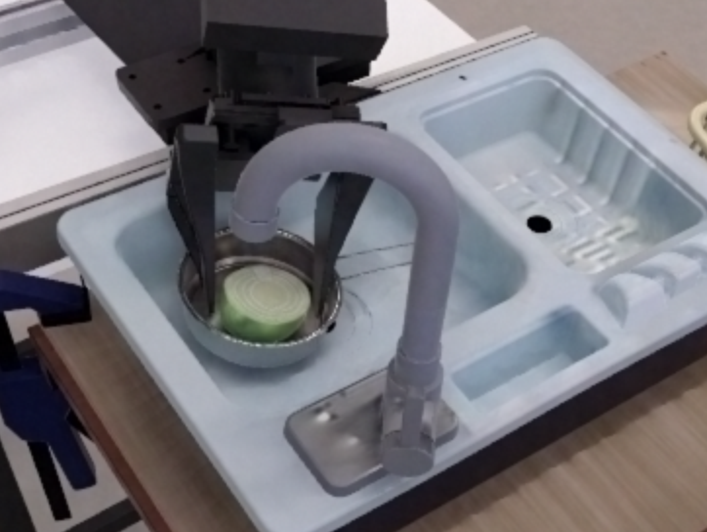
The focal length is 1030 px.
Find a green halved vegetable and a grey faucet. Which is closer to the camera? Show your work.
Green halved vegetable: pixel (250, 311), depth ≈ 59.9 cm
Grey faucet: pixel (377, 147), depth ≈ 39.0 cm
Depths: 39.0 < 59.9
Answer: grey faucet
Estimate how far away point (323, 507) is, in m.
0.508
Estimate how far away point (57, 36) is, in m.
0.859
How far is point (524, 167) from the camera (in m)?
0.756
